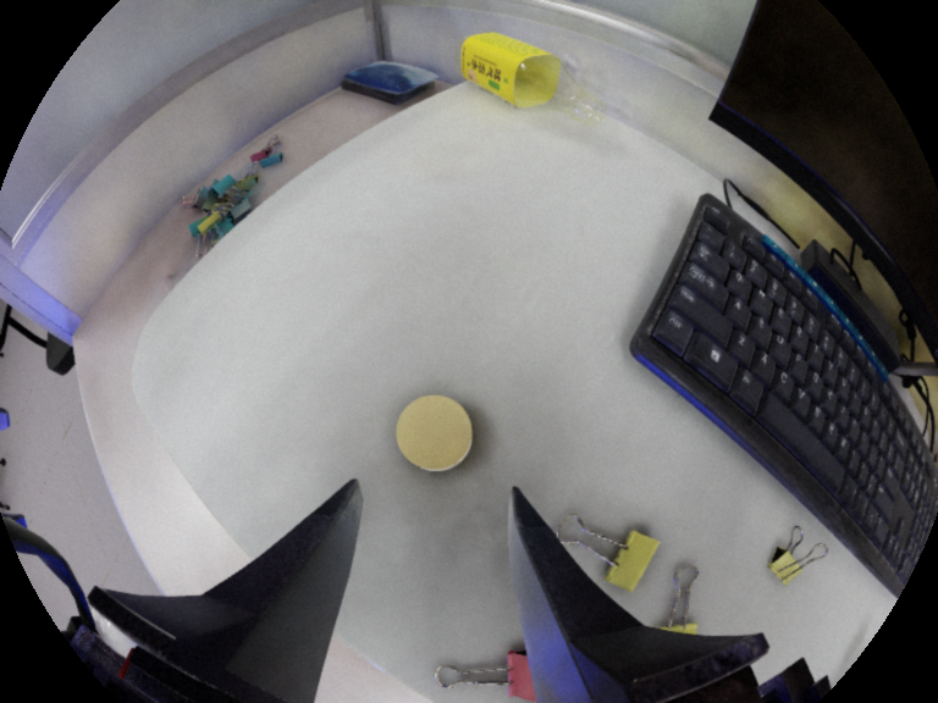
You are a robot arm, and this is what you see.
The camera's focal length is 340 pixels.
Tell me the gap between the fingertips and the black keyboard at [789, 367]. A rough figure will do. About 8 inches
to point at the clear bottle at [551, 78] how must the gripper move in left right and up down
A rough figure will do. 3 inches right / 8 inches up
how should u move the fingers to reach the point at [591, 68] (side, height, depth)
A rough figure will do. 5 inches right / 10 inches up / 10 inches forward
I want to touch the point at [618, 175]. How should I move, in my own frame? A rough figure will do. 5 inches right / 5 inches up / 7 inches forward
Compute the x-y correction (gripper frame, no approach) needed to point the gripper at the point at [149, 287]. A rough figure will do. 13 inches left / 2 inches up
